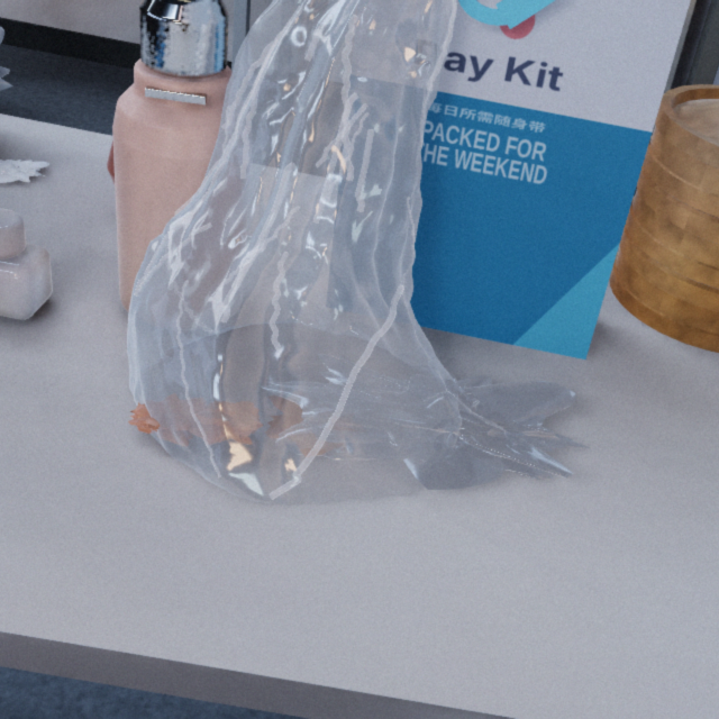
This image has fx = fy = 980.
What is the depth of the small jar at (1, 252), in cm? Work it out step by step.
True span: about 6.7 cm
Endpoints: (1, 208), (1, 315)
Span in pixels = 315 - 208 = 107 px
Distance = focal length * true span / span in pixels = 980 * 6.7 / 107 = 61.4 cm
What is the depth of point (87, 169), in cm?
81.6
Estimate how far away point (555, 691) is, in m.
0.448
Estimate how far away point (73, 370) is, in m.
0.592
